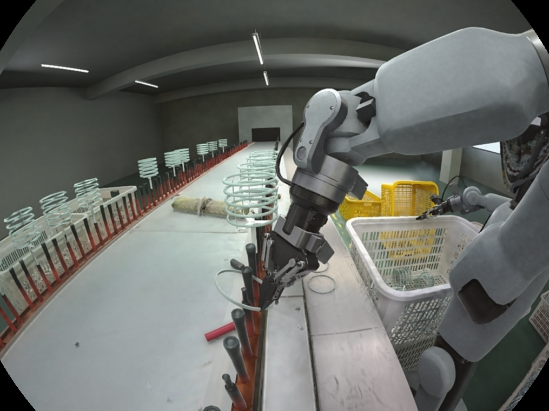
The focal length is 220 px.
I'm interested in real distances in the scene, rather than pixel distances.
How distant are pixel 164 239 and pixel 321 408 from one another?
773 millimetres

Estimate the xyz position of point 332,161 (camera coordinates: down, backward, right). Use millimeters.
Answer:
(-51, -242, 68)

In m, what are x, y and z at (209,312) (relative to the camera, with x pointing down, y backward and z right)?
(0.246, -0.439, -0.148)

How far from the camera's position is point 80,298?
1.332ft

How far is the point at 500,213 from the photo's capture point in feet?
0.82

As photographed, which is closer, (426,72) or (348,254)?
(426,72)

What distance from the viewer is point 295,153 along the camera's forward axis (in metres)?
0.25

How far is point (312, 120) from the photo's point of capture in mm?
236

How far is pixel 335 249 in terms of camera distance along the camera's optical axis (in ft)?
3.40

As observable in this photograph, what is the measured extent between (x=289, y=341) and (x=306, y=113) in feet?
1.35

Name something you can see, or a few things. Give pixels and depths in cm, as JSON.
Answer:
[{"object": "loose ring", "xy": [218, 288], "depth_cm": 31.0}, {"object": "coil", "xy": [260, 224], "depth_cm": 40.7}, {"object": "red peg rack", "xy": [249, 324], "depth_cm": 35.0}, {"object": "white basket", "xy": [456, 225], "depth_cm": 99.5}, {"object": "wrapped roll", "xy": [205, 201], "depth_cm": 97.2}]

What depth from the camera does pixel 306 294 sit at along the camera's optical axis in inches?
29.63

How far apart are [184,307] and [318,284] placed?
52.7cm

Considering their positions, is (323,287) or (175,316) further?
(323,287)

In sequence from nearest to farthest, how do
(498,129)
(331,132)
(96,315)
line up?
(498,129)
(331,132)
(96,315)

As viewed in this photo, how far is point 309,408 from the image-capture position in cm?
23.8

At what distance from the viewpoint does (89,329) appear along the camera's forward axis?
322mm

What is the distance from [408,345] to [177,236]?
45.38 inches
